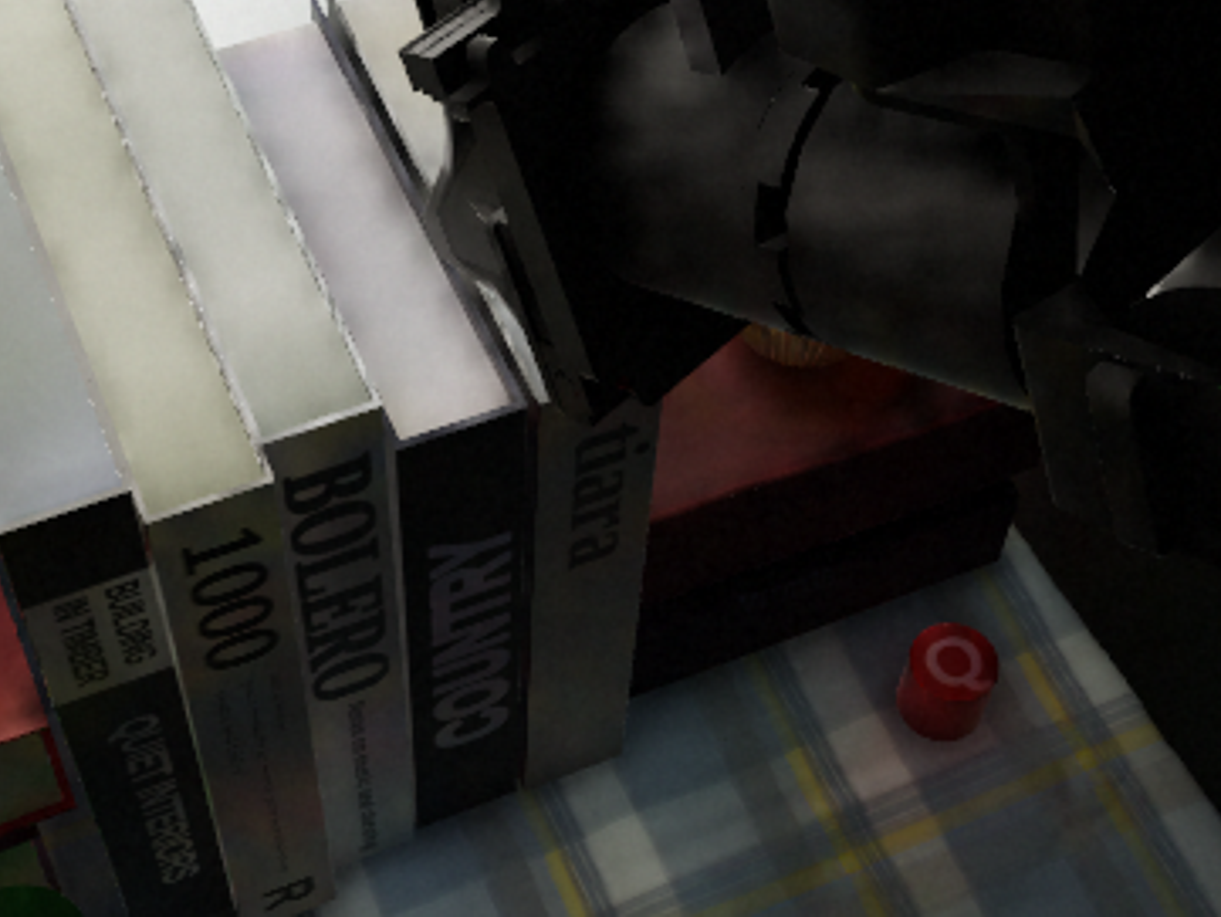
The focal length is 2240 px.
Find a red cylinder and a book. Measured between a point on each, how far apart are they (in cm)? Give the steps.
Red cylinder: pixel (945, 698), depth ≈ 72.2 cm
Book: pixel (356, 746), depth ≈ 65.0 cm
Gap across the image ≈ 18.2 cm
Depth gap = 72.2 - 65.0 = 7.2 cm
Total distance = √(gap across the image² + depth gap²) = √(18.2² + 7.2²) = 19.6 cm
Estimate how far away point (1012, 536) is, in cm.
79.3
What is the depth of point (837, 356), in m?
0.71
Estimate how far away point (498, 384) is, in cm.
56.1
